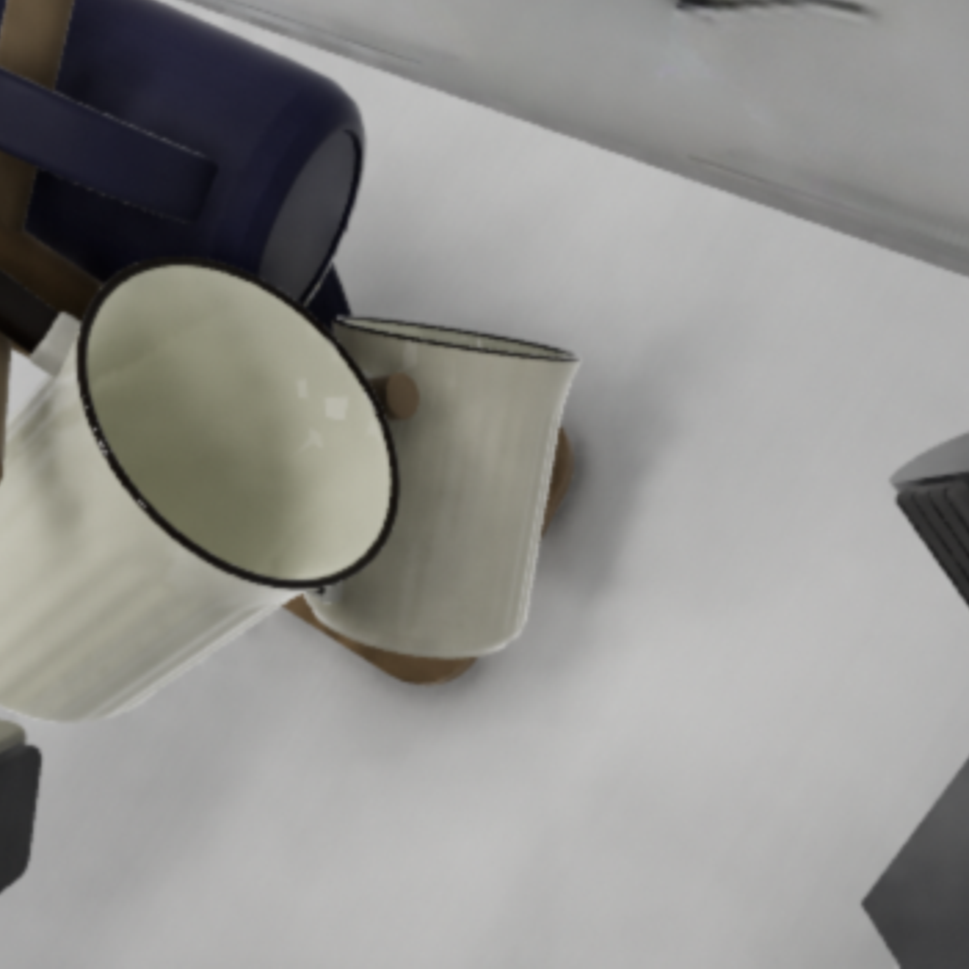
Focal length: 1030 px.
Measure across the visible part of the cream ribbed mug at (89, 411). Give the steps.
Actual span ≈ 9.2 cm
Endpoints: (7, 273), (228, 642)
Span in the image = √((228 − 7)² + (642 − 273)²) = 430 px
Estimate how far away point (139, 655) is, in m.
0.229
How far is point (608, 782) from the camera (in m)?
0.377
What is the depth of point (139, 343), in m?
0.249
